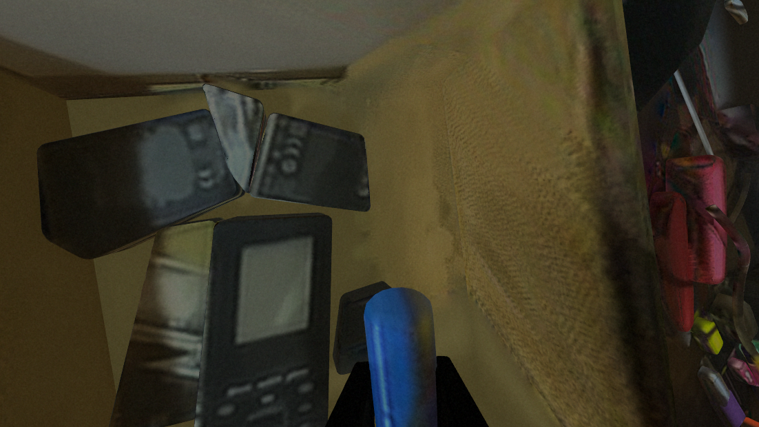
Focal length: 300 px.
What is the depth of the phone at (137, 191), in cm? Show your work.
Actual size ≈ 4.5 cm
Opposite edges: (123, 126), (148, 237)
Size in the image = √((148 − 123)² + (237 − 126)²) = 114 px
Distance = focal length × actual size / size in the image = 300 × 4.5 / 114 = 11.8 cm
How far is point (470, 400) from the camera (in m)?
0.069
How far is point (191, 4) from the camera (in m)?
0.084
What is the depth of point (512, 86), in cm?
12.8
